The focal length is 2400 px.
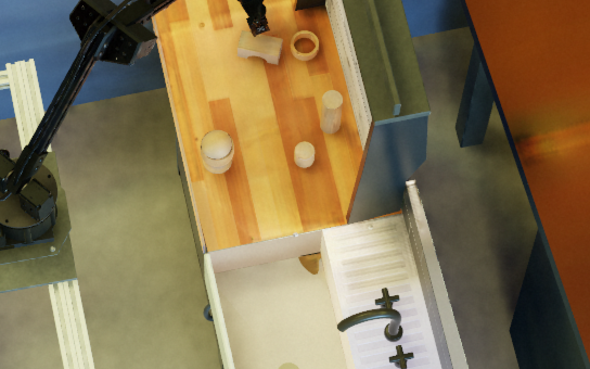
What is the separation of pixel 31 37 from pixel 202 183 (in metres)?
0.464

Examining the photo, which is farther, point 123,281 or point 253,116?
point 123,281

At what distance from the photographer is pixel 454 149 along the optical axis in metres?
3.995

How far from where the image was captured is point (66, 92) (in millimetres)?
3093

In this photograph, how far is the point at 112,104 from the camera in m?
4.008

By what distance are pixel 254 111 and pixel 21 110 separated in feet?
1.088

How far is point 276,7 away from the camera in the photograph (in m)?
3.485

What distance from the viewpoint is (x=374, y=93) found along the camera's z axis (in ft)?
9.979

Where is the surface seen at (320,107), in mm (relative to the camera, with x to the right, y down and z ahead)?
(36, -109, 3429)

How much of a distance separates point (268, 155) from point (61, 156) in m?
0.669

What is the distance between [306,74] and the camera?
11.312 feet

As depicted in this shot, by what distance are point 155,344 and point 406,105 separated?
966mm

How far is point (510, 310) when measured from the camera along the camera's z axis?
12.777 feet

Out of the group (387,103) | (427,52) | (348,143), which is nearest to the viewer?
(387,103)

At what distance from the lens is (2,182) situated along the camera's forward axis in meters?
3.168

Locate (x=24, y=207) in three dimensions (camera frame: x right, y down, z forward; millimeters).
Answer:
(-358, 31, 3181)

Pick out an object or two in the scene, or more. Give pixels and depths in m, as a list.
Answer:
- tall wooden cylinder (331, 116): 3.356 m
- wooden bridge block (257, 48): 3.428 m

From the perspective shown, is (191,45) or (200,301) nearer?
(191,45)
